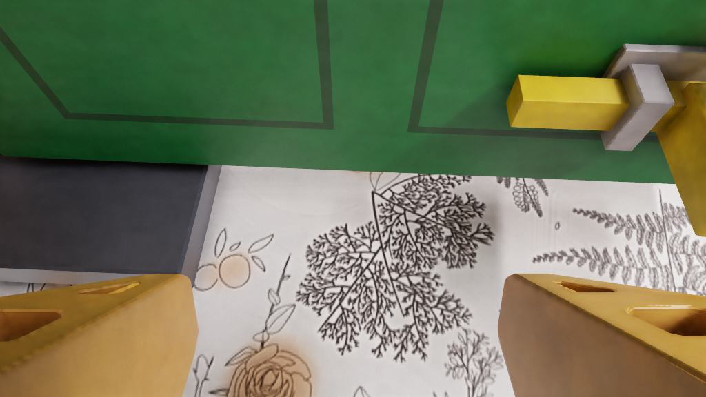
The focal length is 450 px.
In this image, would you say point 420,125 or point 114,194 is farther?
point 114,194

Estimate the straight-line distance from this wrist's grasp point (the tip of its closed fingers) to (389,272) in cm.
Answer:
8.4

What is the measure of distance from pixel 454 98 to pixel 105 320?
0.324 feet

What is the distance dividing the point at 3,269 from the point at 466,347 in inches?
5.95

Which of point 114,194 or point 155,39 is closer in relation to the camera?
point 155,39

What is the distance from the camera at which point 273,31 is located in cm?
10.4

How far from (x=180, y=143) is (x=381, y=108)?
6.6 cm

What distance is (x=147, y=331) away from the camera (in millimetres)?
58

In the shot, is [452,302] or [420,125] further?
[452,302]

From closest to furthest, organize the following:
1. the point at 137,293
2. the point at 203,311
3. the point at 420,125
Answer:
the point at 137,293, the point at 420,125, the point at 203,311

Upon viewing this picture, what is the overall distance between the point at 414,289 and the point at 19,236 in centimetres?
13.3

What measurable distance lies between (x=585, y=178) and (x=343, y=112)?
8.6cm

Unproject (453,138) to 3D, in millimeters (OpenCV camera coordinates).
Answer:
(30, -18, 135)

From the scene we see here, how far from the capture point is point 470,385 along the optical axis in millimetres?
139

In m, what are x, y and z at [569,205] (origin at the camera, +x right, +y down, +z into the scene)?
(0.084, 0.003, 0.173)

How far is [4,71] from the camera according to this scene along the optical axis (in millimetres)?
120

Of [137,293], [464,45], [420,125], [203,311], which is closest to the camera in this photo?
[137,293]

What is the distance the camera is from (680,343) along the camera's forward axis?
0.040m

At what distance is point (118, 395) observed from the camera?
0.052 metres

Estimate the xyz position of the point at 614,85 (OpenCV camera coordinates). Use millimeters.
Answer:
(63, -27, 107)

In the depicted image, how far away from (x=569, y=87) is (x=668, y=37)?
2.3 cm

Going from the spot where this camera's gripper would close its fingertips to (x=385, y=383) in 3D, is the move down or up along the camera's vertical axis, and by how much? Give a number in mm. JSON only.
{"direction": "down", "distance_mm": 40}

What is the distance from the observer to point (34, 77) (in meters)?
0.121

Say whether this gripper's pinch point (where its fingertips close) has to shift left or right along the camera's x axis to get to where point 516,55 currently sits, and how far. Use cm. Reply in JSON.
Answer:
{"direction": "right", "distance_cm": 4.0}

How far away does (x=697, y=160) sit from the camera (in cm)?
10.0

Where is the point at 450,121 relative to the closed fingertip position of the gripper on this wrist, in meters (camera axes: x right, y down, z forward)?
(0.028, -0.040, 0.053)

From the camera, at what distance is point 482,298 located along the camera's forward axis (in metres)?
0.154
